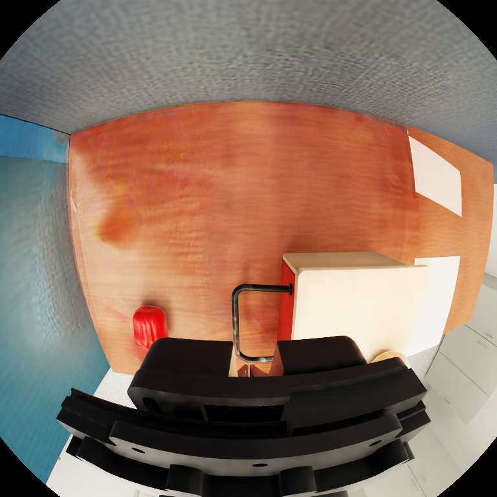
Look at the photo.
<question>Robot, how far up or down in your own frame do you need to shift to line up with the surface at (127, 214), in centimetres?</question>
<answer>up by 9.4 cm</answer>
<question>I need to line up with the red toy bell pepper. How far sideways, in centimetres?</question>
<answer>left by 11.8 cm</answer>
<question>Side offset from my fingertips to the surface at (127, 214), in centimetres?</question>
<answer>left by 14.8 cm</answer>
